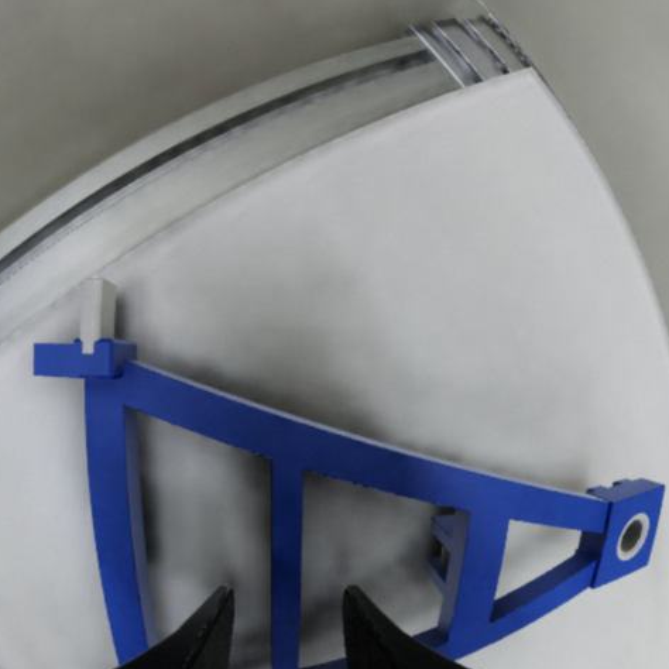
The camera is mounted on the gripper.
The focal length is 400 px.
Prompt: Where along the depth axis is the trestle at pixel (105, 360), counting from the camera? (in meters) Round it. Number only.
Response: 0.08

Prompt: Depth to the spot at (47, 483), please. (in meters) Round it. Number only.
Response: 0.09

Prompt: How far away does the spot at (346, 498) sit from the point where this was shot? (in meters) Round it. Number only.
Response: 0.12

